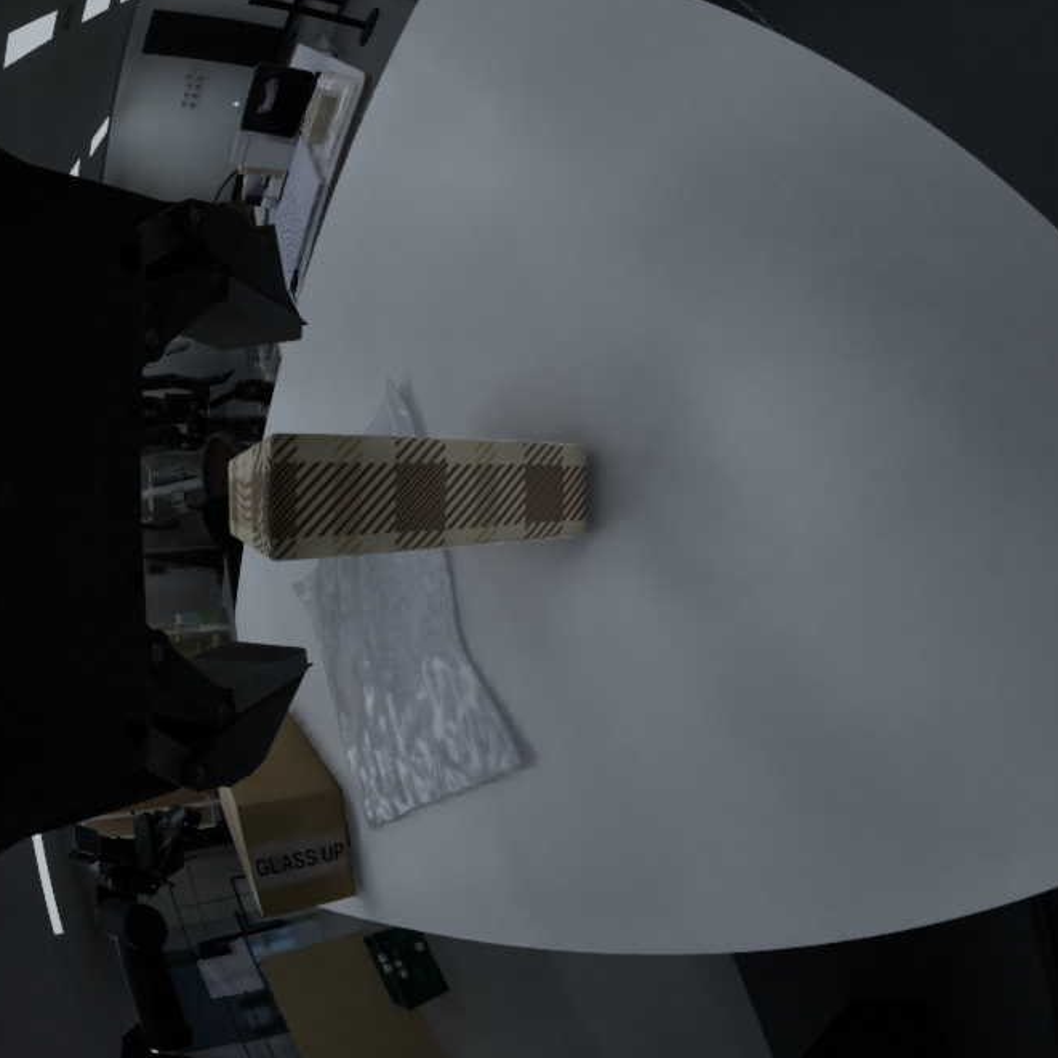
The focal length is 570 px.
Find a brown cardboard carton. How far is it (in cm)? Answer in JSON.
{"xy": [282, 845], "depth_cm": 42.4}
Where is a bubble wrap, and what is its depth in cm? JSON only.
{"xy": [436, 695], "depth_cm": 28.3}
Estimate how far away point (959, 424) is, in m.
0.098
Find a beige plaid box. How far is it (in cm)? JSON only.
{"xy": [344, 512], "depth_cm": 14.0}
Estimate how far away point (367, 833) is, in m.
0.422
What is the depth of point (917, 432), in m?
0.106
